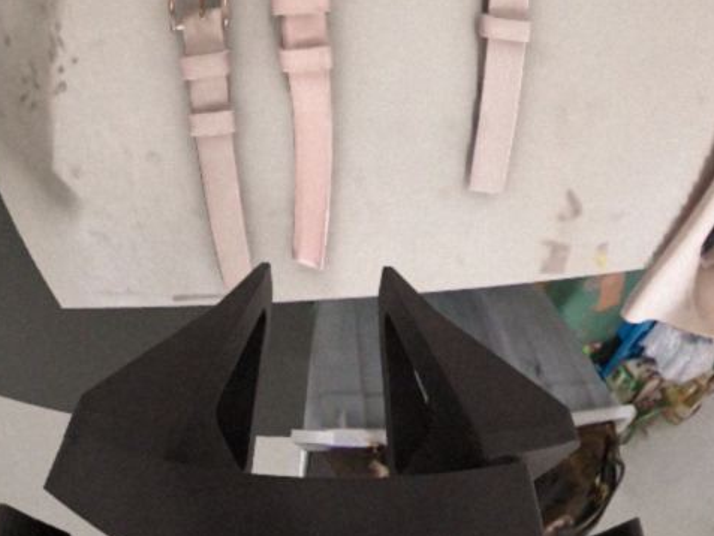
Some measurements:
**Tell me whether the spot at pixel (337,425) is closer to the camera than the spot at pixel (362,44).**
no

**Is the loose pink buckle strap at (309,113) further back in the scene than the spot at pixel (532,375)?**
no

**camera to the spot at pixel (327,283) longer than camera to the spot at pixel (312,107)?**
yes

